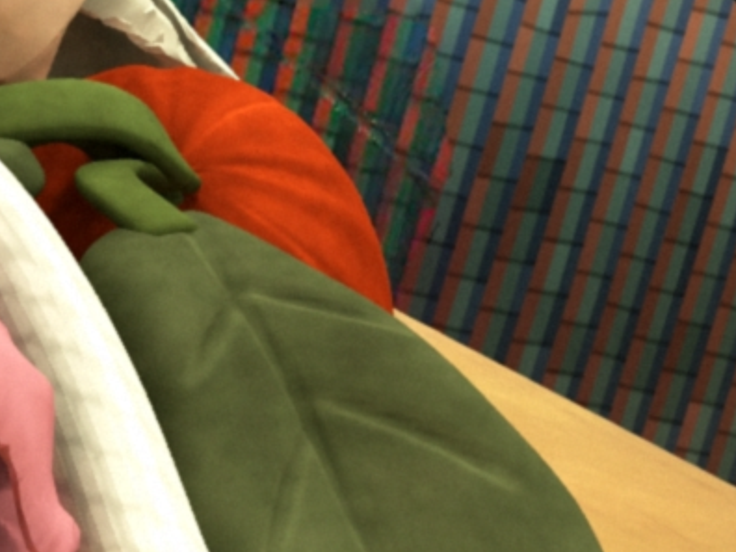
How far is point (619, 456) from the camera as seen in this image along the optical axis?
537 millimetres

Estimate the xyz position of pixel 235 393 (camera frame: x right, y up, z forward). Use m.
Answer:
(-0.017, -0.015, 0.259)

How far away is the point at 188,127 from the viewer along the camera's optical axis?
1.028 ft

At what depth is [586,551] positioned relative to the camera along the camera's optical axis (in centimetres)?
26.0

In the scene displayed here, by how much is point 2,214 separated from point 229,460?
41 millimetres

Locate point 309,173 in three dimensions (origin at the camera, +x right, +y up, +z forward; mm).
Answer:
(-9, 16, 320)

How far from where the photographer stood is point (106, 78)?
12.77 inches

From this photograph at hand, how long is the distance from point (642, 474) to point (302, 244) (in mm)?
230

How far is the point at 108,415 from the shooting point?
23.1 centimetres

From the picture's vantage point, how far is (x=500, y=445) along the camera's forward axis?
0.264m

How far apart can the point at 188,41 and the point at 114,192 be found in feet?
0.284

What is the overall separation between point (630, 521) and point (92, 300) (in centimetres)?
24.3

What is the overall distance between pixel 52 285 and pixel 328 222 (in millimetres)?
84

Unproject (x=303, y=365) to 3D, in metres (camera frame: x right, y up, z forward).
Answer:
(-0.008, -0.011, 0.265)

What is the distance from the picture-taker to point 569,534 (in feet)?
0.855

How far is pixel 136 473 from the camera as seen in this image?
0.228m

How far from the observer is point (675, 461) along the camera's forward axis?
0.554m
